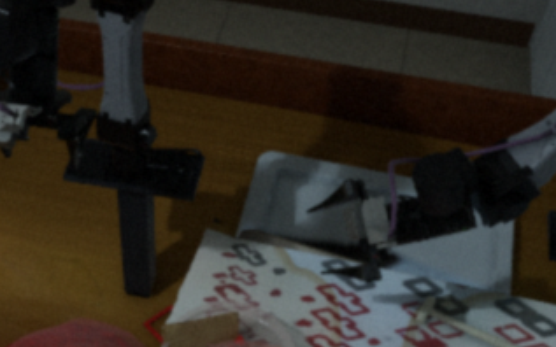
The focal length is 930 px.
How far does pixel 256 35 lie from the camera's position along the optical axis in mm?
3125

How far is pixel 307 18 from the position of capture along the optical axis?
3207 millimetres

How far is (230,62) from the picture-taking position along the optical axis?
2.15m

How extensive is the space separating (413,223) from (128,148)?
19.11 inches

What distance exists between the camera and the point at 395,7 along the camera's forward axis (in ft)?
10.34

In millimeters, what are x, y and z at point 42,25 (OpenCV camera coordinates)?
(-268, -170, 1055)

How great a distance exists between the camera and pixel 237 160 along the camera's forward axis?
2.09m

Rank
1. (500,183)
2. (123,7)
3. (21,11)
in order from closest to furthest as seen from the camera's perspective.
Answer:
1. (21,11)
2. (500,183)
3. (123,7)

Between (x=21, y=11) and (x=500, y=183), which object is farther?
(x=500, y=183)

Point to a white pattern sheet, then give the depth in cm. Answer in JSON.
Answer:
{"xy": [335, 340], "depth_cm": 138.3}

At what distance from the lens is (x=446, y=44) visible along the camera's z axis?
3158 mm

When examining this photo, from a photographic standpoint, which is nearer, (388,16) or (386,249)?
(386,249)

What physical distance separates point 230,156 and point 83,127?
3.155ft

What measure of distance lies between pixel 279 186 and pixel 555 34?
4.149ft

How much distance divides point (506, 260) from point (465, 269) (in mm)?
80

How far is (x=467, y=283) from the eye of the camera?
1.88 meters

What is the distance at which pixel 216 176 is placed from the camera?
2052mm

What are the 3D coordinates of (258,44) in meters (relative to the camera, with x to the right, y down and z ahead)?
(-0.067, -0.419, 3.095)
